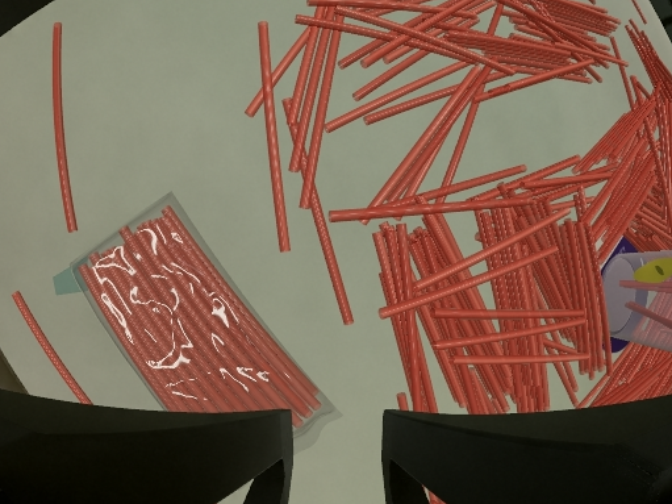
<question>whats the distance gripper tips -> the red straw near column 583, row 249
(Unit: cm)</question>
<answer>~21.0 centimeters</answer>
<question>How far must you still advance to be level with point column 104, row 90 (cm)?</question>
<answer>~7.9 centimeters</answer>
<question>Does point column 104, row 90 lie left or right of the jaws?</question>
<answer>left</answer>
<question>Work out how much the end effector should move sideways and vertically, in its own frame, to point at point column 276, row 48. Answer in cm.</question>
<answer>3.6 centimeters left, 15.8 centimeters up</answer>
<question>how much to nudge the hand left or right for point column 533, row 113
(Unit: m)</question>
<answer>0.146 meters right</answer>
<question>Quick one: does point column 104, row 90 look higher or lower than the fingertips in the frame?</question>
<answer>higher</answer>
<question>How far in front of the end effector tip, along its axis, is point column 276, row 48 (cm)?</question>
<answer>~10.5 centimeters</answer>
